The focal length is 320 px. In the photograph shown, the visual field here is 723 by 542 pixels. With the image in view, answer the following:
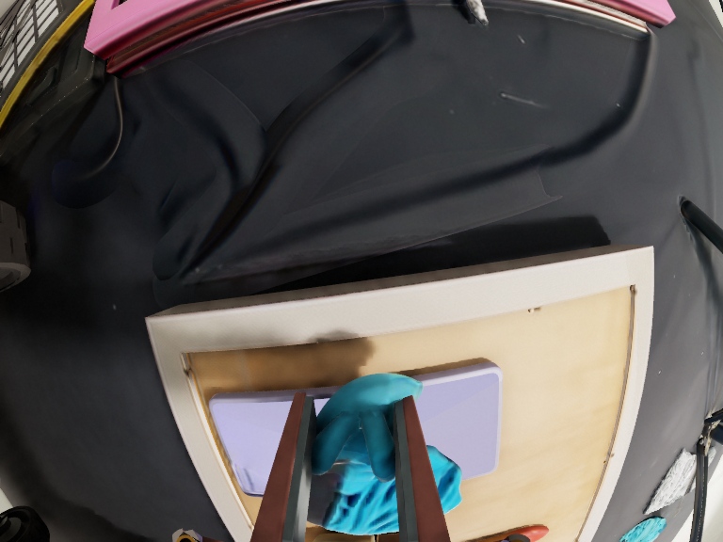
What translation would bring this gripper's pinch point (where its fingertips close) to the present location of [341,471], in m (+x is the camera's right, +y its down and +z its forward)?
(-0.006, 0.036, 0.008)

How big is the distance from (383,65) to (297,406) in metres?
0.186

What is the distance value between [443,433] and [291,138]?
0.587 ft

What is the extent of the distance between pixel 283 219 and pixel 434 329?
0.103 metres

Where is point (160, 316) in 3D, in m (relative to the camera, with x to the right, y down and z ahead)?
(-0.106, 0.024, 0.142)

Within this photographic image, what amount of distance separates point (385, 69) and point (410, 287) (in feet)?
0.432

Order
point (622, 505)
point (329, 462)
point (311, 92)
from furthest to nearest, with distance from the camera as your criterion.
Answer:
point (622, 505) > point (311, 92) > point (329, 462)

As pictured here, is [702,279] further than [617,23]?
Yes

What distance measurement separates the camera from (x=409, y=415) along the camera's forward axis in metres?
0.104

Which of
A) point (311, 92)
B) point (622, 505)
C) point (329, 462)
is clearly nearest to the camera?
point (329, 462)

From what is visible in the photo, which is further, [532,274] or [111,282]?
[111,282]

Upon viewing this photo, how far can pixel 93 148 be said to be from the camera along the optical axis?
0.559ft

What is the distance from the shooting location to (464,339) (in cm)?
14.5

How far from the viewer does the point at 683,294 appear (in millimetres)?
181

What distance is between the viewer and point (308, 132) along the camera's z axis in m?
0.167

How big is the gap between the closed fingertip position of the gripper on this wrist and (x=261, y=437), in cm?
6.2

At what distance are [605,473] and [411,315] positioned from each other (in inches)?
8.24

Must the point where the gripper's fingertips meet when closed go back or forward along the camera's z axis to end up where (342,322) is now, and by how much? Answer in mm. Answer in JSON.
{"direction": "forward", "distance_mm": 23}

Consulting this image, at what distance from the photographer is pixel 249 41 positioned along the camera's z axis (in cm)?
16.5

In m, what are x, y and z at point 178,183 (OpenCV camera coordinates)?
(-0.118, -0.057, 0.174)

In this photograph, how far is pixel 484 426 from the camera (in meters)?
0.140

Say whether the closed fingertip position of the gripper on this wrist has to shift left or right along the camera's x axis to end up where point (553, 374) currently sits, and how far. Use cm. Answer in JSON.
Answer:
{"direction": "right", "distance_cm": 11.0}

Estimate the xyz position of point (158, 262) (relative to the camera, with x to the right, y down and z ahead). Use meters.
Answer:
(-0.134, -0.006, 0.179)

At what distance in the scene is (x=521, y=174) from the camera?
17.0cm

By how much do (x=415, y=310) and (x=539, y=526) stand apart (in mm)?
210

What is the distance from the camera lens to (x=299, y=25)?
16.4cm

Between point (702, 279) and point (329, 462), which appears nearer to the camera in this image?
point (329, 462)
